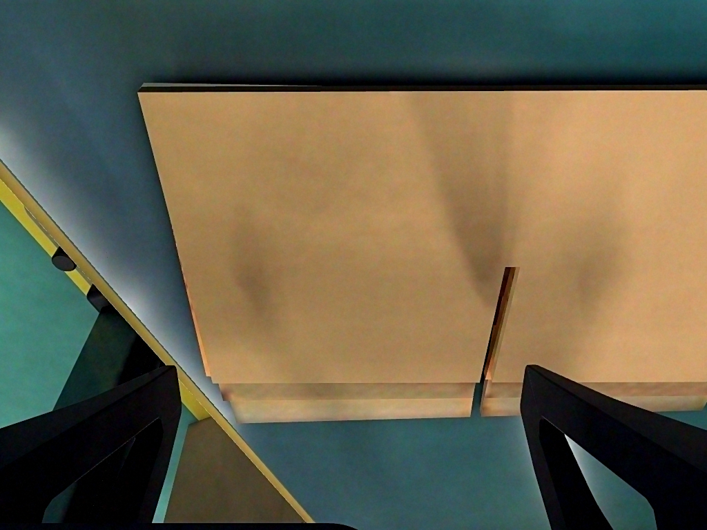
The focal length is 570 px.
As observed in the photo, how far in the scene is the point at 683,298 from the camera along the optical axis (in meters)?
0.160

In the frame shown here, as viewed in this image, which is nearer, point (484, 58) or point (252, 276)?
point (484, 58)

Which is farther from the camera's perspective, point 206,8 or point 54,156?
point 54,156

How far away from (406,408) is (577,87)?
0.424 feet

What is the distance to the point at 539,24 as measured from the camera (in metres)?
0.125

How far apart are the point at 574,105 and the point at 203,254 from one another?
0.316 feet

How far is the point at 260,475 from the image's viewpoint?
1.380 metres

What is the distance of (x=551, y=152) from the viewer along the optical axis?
13.0 centimetres

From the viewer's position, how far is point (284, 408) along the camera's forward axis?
20.9 cm

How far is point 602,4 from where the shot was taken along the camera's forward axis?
123 millimetres

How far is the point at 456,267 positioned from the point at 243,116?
6.7cm

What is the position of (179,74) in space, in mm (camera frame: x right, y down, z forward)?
(-41, -44, 133)

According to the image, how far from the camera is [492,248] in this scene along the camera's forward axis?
0.148m

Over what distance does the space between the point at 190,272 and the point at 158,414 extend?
1.53 inches

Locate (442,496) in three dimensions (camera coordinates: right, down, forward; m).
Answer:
(0.041, 0.105, 0.259)

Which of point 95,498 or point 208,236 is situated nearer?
point 208,236

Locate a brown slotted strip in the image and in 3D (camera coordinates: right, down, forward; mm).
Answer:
[400, 199], at (11, -16, 138)

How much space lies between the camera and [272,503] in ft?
4.282
